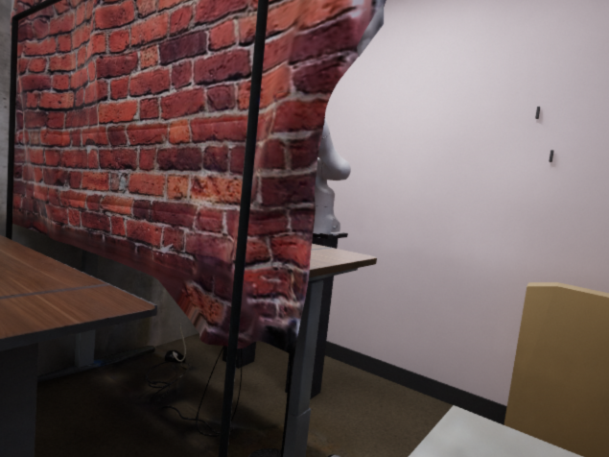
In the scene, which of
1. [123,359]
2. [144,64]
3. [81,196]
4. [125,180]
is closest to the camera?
[144,64]

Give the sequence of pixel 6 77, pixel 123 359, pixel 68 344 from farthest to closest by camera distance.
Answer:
pixel 123 359 → pixel 68 344 → pixel 6 77

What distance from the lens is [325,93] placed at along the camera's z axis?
2.412ft

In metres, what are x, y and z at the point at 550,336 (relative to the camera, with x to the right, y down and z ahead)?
(1.125, 0.492, 1.739)

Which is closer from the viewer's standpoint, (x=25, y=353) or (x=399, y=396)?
(x=25, y=353)

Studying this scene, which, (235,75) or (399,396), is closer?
(235,75)

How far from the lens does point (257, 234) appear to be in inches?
31.96

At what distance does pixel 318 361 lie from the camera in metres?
2.037

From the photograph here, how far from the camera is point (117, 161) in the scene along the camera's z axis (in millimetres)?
1169

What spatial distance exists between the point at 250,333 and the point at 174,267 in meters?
0.299

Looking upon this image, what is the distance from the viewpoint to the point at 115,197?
1178 millimetres

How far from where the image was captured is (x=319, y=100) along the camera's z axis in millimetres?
739

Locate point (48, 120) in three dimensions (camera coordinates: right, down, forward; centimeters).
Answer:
(-95.3, -40.2, 141.3)

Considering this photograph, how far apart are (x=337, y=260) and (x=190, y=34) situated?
0.797 meters

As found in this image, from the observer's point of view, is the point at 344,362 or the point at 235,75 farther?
the point at 344,362

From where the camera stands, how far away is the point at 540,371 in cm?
176.5

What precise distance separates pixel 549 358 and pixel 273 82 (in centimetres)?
176.8

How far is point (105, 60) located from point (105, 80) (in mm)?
58

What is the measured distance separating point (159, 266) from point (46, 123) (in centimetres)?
83.5

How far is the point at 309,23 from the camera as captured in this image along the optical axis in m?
0.728

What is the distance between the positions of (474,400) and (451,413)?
2.318 feet

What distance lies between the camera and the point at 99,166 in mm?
1221

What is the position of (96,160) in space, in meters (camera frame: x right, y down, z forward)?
(-0.675, -0.219, 1.232)
